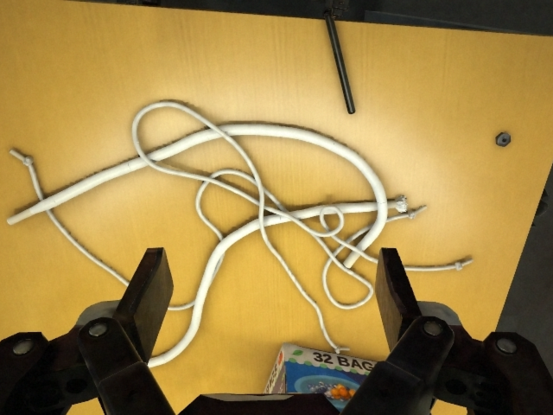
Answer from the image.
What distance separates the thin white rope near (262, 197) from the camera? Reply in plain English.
Looks like 58.5 cm.
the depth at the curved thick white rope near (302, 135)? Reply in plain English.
About 56.1 cm.
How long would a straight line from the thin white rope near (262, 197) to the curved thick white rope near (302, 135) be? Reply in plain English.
It's about 9.7 cm.
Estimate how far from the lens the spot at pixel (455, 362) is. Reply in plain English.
Looks like 12.0 cm.
